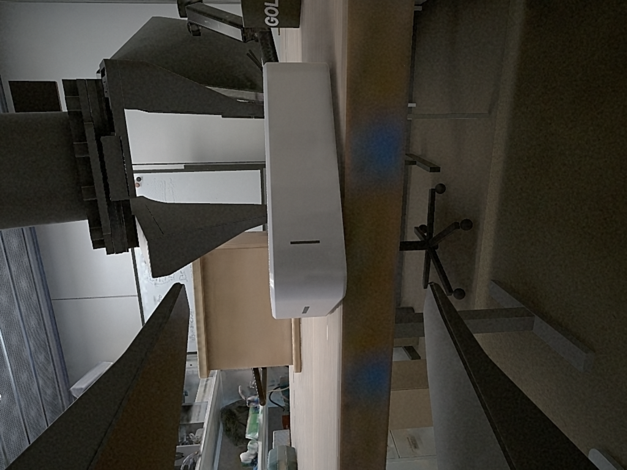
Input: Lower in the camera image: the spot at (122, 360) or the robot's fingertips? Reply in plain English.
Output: In the camera image, the spot at (122, 360) appears lower than the robot's fingertips.
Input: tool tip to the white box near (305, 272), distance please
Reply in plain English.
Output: Distance from the fingertips to the white box near (305, 272): 1.8 cm.
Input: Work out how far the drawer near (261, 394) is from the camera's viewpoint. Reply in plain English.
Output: The photo places the drawer at a depth of 48.1 cm.
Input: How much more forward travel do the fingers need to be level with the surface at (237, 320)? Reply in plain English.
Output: Along the tool axis, the surface at (237, 320) sits beyond the tool tip by 23.5 cm.
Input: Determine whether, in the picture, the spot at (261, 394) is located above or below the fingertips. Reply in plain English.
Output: The spot at (261, 394) appears below the fingertips in the picture.
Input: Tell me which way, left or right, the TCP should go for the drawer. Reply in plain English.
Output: To reach the drawer, the hand has to go left.
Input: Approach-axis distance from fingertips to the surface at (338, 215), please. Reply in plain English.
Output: The axial distance from the jaws to the surface at (338, 215) is 3.4 cm.
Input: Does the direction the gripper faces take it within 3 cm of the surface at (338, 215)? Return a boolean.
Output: true
